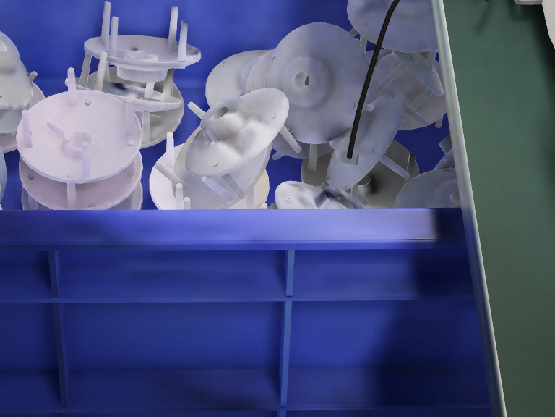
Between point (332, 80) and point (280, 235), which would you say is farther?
point (332, 80)

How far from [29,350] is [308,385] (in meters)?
0.148

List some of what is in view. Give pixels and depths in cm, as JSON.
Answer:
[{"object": "white disc", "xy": [55, 156], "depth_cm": 129.7}]

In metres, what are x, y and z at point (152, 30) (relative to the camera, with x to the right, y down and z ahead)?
(-0.093, -0.131, 1.425)

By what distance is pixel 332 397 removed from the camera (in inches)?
39.77

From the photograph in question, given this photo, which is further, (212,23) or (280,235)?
(212,23)

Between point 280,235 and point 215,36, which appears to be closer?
point 280,235

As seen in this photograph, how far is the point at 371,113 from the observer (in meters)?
1.341

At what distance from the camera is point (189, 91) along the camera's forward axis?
1.454 m

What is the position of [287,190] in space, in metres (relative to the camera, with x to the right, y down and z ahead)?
(0.006, -0.012, 1.265)

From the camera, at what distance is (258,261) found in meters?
0.951

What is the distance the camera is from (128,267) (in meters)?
0.949

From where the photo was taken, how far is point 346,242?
910 mm

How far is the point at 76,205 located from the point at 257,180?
4.89 inches

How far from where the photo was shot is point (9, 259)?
0.944m

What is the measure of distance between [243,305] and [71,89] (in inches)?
14.94

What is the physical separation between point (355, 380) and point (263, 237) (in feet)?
0.464

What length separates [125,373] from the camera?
1.017m
